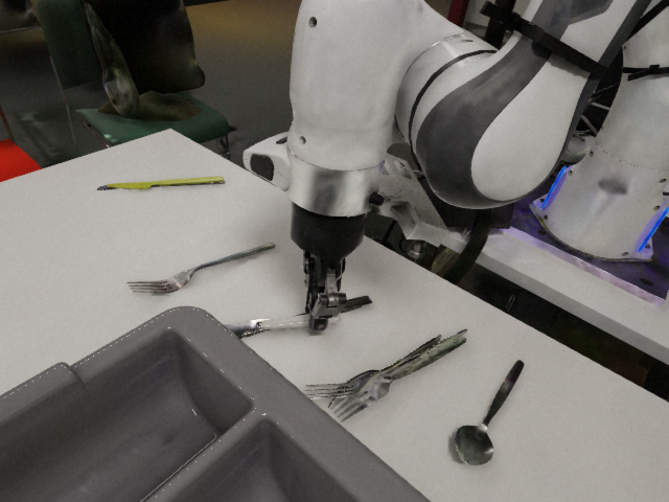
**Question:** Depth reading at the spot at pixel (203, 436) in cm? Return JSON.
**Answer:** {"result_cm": 42.2}

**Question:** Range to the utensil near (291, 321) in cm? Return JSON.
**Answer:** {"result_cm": 52.7}

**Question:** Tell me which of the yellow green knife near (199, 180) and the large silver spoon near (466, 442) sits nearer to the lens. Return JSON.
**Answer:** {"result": "large silver spoon"}

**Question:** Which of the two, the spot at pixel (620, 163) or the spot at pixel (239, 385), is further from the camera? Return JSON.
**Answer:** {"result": "spot at pixel (620, 163)"}

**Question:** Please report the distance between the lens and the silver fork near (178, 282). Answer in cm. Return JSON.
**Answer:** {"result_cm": 57.1}

